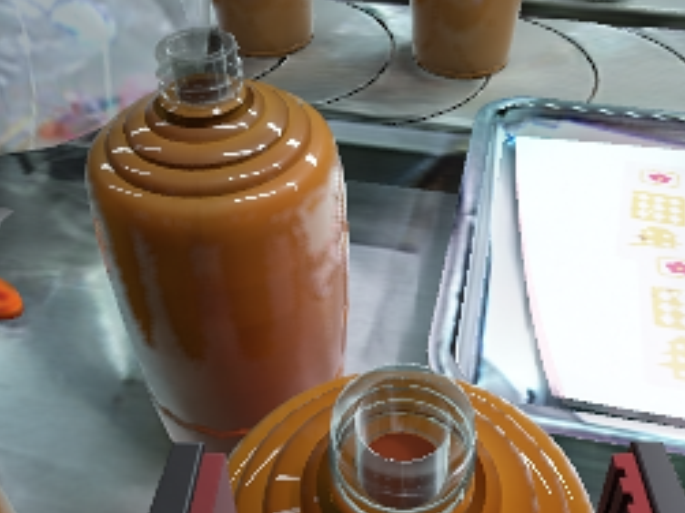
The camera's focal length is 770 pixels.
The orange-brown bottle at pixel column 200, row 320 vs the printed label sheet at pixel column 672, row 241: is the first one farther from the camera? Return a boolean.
False
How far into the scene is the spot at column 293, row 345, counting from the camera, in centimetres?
Roughly 27.5 centimetres.
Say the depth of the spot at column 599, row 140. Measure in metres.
Roughly 0.472 metres.
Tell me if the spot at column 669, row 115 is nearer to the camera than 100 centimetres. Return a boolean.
True
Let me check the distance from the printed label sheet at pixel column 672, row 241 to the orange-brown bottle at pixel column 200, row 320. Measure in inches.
Roughly 9.7 inches.
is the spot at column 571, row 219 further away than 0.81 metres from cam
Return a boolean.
False
